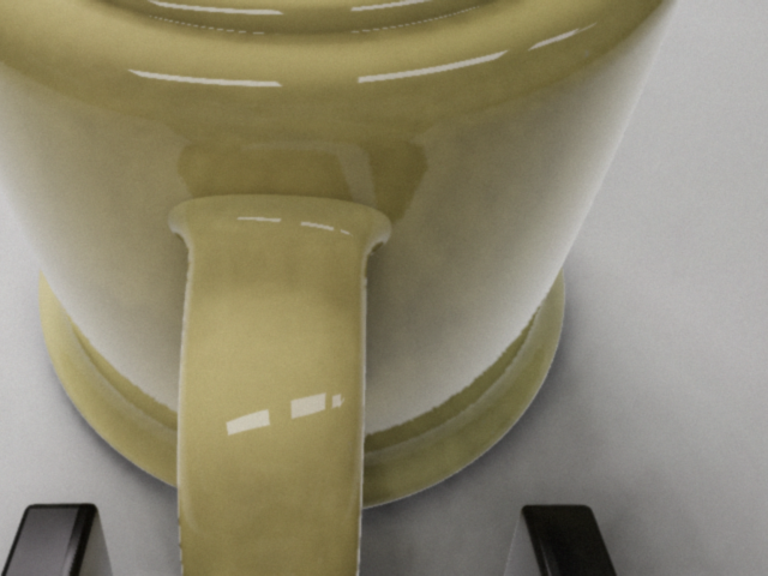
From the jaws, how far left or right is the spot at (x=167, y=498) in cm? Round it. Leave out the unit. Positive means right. -2
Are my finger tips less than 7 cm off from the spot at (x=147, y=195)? Yes.
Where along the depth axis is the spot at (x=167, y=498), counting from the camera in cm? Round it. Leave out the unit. 14
